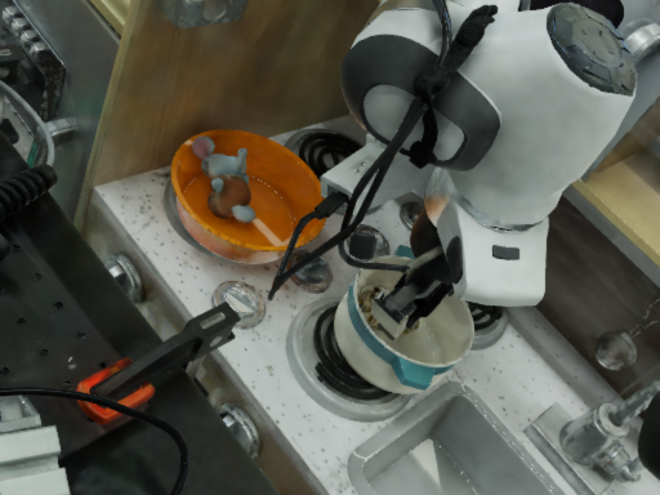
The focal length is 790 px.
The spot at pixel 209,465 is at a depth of 47.5 centimeters.
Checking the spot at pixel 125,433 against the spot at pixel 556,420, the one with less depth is the spot at pixel 125,433.
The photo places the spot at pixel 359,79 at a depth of 50.1 centimeters.
